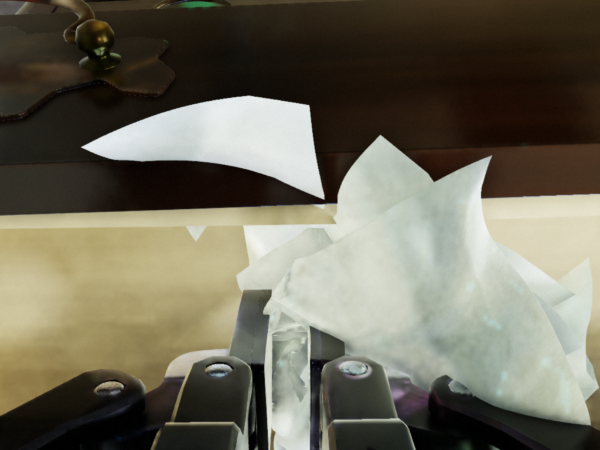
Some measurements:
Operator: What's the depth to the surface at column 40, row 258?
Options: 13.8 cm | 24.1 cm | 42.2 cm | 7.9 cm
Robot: 24.1 cm
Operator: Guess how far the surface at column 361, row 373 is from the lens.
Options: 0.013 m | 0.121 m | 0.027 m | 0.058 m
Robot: 0.121 m
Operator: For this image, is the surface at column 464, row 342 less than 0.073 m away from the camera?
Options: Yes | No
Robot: No
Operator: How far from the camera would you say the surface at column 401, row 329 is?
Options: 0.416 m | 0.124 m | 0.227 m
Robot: 0.124 m
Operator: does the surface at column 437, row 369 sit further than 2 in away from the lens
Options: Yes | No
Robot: Yes
